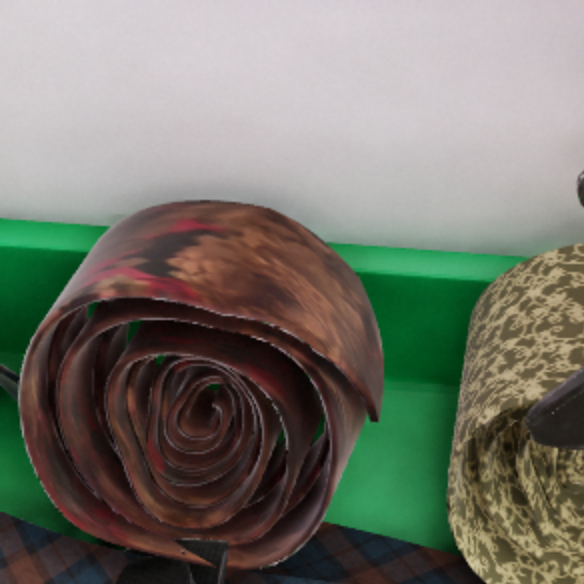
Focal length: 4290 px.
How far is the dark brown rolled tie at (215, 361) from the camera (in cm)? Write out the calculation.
True size ≈ 11.7 cm
Opposite edges: (112, 543), (295, 221)
Size in pixels = √((295 - 112)² + (543 - 221)²) = 370 px
Depth = focal length · true size / size in pixels = 4290 · 11.7 / 370 = 135.7 cm
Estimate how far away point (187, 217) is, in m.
1.353
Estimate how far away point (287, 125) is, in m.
1.329
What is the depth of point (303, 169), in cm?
135.0
